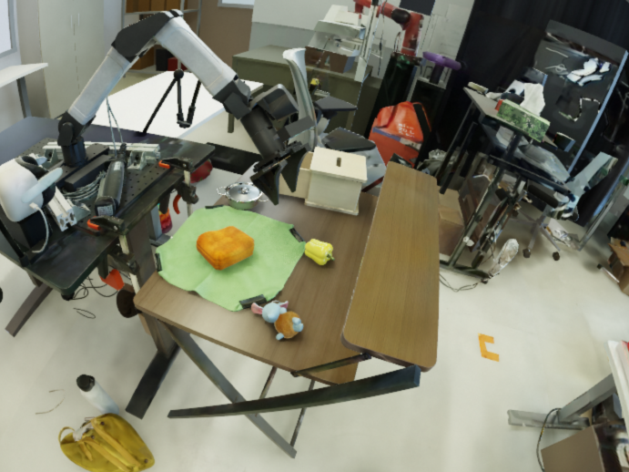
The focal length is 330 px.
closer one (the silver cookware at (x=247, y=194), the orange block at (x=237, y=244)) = The orange block
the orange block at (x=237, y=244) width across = 10.6 cm
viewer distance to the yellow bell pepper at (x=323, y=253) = 71.6 cm
